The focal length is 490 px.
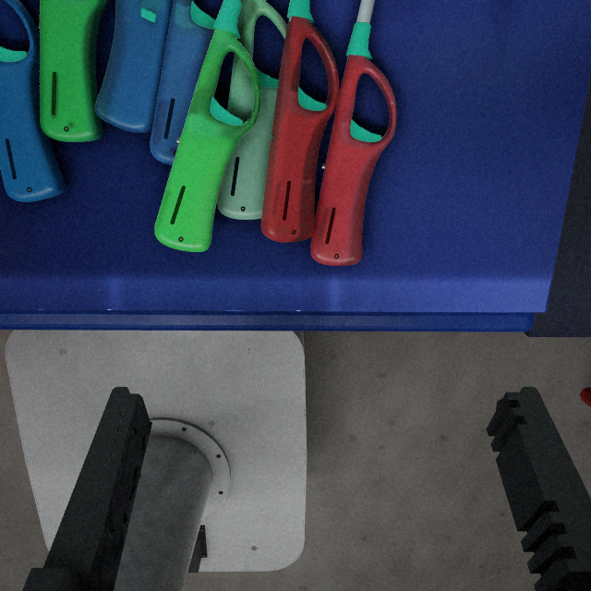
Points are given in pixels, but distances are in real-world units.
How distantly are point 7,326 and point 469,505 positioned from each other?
136.2 cm

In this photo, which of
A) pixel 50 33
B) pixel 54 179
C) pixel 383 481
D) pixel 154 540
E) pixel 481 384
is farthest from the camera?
pixel 383 481

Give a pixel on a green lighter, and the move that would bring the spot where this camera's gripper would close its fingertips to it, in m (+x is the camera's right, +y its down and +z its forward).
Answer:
(199, 183), offset (-0.069, -0.100, 0.207)

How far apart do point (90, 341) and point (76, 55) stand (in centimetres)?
65.1

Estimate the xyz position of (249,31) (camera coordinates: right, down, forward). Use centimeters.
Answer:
(-2.9, -16.9, 31.4)

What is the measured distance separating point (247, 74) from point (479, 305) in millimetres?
244

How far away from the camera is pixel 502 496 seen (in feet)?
4.553

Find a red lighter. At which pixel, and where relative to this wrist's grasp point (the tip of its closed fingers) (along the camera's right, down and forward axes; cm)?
(338, 213), offset (2.4, -8.5, 23.2)

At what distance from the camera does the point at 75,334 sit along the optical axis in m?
0.872

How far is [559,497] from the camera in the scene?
0.303 ft

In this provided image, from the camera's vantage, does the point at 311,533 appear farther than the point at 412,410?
Yes

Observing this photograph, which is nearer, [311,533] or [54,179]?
[54,179]

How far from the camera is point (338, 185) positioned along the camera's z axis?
0.341 metres

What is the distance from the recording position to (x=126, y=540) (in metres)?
0.704

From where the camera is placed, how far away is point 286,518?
1.008 m

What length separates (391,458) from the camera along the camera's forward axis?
134.4cm

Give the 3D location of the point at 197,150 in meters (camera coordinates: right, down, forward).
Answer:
(-0.064, -0.094, 0.317)

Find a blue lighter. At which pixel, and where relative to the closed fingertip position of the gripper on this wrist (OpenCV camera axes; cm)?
(131, 46), offset (-11.1, -18.5, 19.7)

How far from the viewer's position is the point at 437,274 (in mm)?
380

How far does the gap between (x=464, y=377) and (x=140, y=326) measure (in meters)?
1.043
